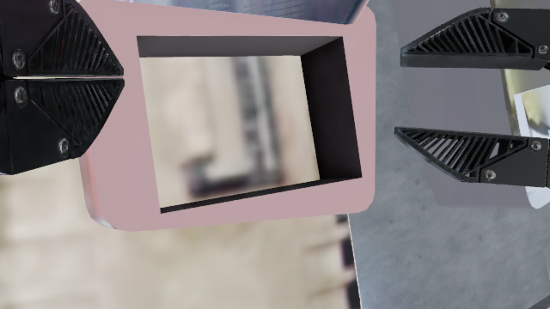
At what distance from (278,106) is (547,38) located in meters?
0.150

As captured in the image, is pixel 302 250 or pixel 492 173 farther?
pixel 302 250

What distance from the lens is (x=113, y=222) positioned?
0.214m

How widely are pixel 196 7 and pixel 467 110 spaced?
0.955ft

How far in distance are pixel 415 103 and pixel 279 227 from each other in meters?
0.251

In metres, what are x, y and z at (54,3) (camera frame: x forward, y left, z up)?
(0.144, 0.064, 0.044)

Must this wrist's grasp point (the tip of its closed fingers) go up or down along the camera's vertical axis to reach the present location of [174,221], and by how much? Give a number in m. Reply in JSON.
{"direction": "down", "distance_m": 0.061}

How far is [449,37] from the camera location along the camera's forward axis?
10.04 inches

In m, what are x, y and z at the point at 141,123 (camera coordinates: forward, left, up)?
(0.223, 0.060, 0.014)

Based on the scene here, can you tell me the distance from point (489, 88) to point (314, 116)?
18.4cm

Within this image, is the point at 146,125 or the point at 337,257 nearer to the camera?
the point at 146,125

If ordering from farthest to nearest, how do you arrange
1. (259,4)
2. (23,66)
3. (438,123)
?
(438,123) → (259,4) → (23,66)

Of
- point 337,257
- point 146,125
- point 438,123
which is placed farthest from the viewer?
point 438,123

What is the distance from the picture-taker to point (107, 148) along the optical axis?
0.705ft

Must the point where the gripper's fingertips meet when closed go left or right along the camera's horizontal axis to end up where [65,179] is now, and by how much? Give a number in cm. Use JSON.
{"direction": "left", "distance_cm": 3.0}

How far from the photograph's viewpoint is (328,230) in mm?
319

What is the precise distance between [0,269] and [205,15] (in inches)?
6.07

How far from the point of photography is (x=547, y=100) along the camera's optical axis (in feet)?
1.391

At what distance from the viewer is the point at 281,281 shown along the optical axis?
0.967ft

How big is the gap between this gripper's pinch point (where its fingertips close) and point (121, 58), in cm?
3.1

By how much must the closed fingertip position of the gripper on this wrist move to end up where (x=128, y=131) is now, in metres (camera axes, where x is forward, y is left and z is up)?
(0.027, -0.007, -0.020)

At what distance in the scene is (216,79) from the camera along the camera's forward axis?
0.952ft

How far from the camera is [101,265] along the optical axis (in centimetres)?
24.3

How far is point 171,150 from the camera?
0.270 meters

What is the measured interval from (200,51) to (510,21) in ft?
0.526

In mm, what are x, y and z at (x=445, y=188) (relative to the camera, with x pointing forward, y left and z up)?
(486, -168, -33)

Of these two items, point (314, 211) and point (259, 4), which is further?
point (314, 211)
